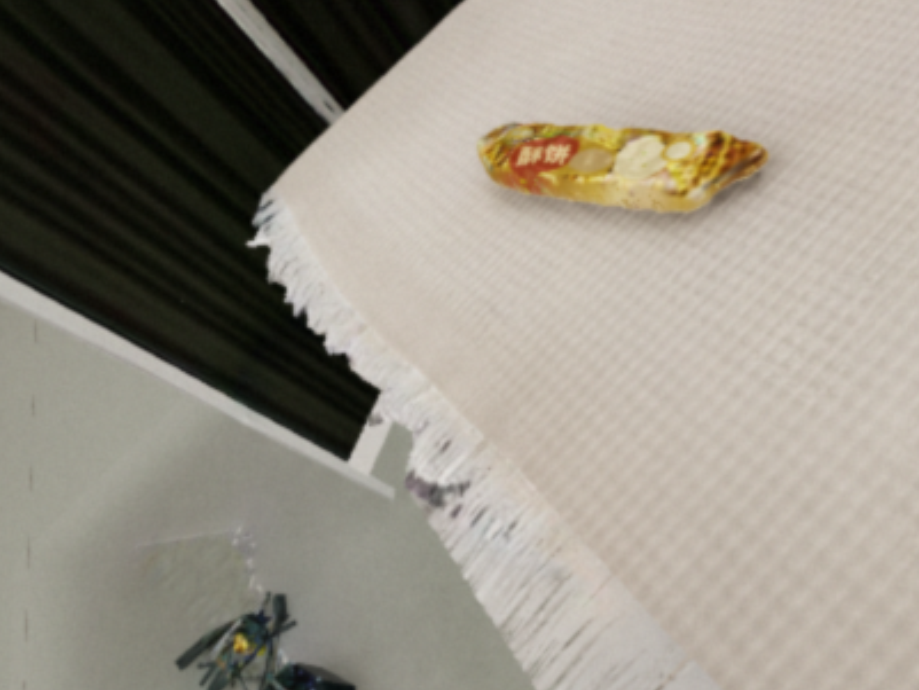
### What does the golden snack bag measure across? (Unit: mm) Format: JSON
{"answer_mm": 49}

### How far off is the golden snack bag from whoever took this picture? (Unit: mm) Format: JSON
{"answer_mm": 368}

